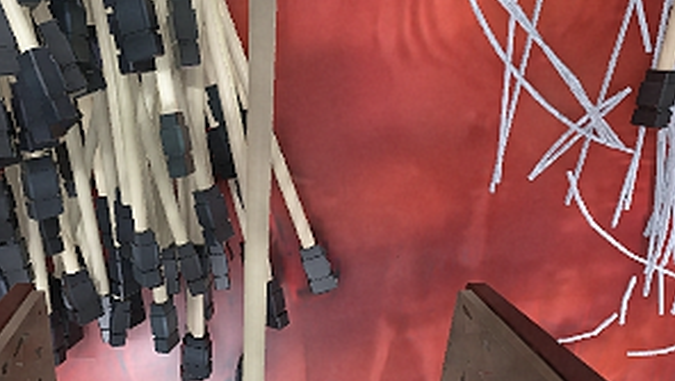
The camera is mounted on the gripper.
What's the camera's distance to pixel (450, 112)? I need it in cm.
Approximately 22.1cm.

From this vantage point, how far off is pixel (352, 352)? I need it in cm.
Somewhere near 24.3cm.

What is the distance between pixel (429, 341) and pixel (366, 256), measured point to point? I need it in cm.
Approximately 5.4cm.

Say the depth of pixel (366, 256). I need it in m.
Around 0.230m.

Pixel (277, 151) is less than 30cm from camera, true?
Yes

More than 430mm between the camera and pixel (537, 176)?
No

